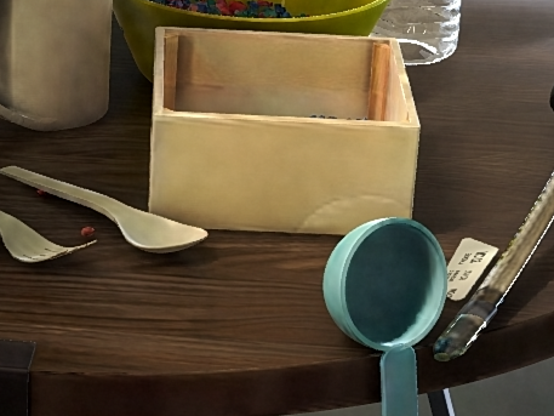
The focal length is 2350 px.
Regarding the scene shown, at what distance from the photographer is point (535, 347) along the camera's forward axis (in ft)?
3.680

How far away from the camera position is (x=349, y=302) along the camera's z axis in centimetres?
109.0

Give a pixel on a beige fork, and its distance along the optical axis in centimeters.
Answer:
(15,231), 115.0 centimeters

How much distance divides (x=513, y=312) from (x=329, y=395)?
109 mm

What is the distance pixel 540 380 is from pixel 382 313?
958 mm

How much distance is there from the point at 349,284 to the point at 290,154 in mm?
102

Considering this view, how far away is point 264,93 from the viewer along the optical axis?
1.289m

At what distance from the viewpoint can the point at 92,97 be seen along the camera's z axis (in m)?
1.299

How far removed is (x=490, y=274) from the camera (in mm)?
1125

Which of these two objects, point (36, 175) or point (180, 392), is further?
point (36, 175)

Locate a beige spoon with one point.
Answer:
(133, 229)

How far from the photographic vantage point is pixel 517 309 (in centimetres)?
112.1

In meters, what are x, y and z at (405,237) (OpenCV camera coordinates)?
(0.059, 0.013, 1.083)

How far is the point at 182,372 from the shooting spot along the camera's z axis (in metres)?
1.040

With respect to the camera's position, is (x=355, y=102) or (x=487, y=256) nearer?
(x=487, y=256)

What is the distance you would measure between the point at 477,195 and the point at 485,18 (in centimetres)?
29.9

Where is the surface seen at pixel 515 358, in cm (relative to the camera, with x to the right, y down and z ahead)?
(11.3, 7.1, 111.6)

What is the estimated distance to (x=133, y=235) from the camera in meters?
1.160

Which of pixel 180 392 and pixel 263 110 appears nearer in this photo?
pixel 180 392

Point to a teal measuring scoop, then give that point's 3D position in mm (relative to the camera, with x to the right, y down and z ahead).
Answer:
(406, 295), at (60, 41, 1093)

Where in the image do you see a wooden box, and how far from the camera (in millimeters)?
[306,167], 1170 millimeters
